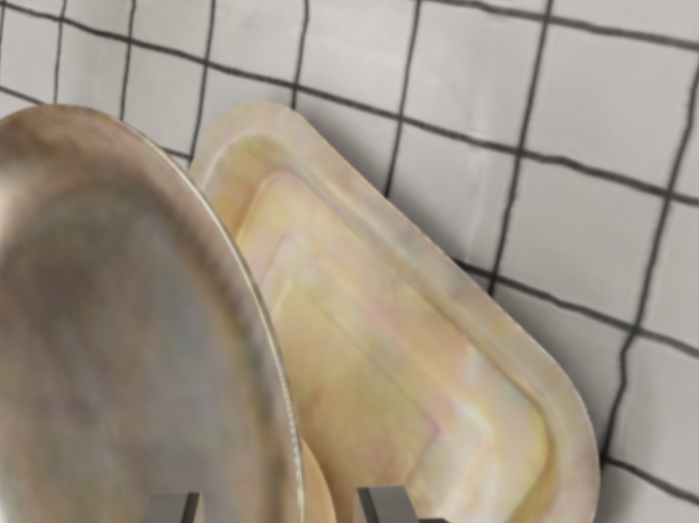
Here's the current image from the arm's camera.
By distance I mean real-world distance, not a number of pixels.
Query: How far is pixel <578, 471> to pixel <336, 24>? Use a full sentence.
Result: The real-world distance between pixel <578, 471> and pixel <336, 24> is approximately 16.4 cm.
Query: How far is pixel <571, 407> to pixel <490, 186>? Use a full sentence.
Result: The real-world distance between pixel <571, 407> and pixel <490, 186> is approximately 7.2 cm.
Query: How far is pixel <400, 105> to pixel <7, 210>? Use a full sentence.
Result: The real-world distance between pixel <400, 105> and pixel <7, 210> is approximately 14.0 cm.
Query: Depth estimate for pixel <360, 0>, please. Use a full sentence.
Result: From the look of it, pixel <360, 0> is 35.2 cm from the camera.
